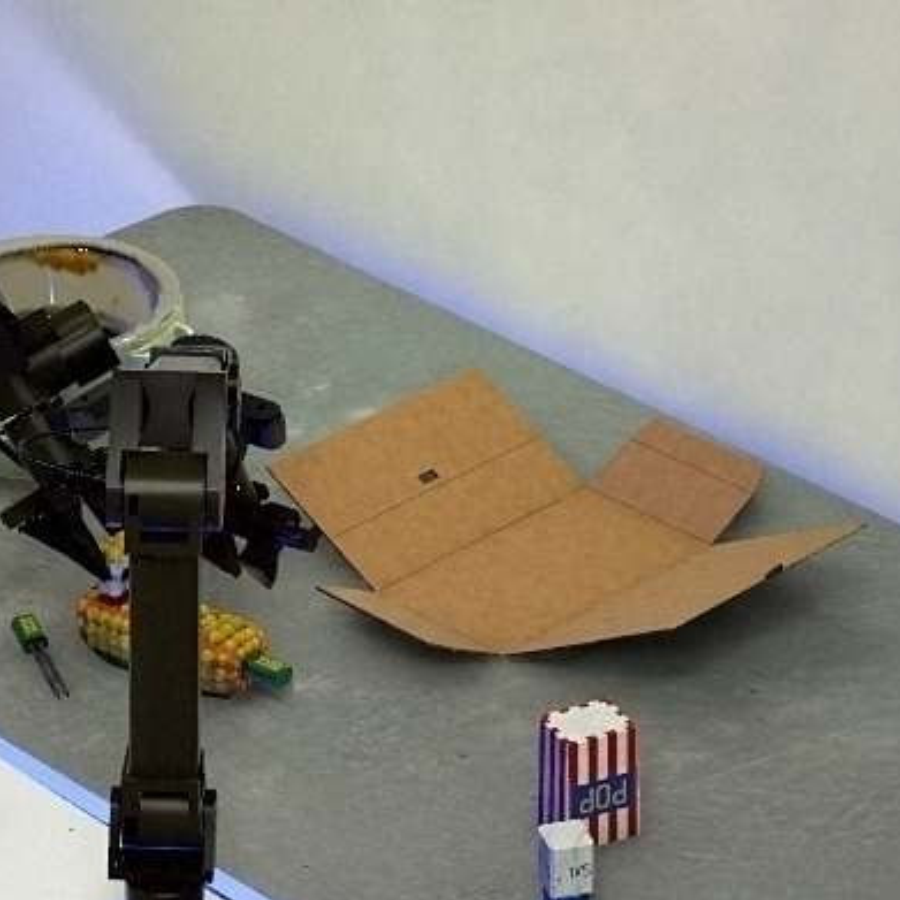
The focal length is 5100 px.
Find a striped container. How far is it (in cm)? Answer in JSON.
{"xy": [606, 758], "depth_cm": 402.9}
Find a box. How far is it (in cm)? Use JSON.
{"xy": [498, 514], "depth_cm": 452.0}
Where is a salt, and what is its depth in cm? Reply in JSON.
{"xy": [555, 845], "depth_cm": 393.9}
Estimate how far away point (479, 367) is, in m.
4.79
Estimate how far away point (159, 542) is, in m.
3.78
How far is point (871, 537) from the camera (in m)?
4.49
